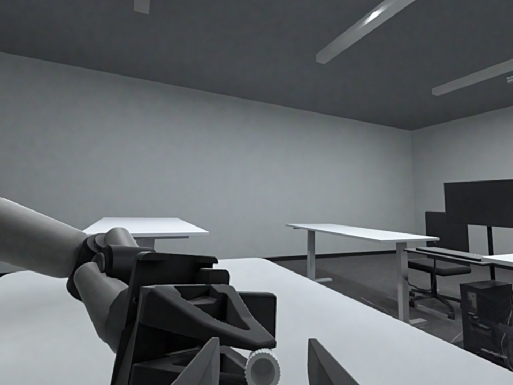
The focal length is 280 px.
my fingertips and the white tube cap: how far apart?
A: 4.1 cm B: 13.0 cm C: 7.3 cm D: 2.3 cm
A
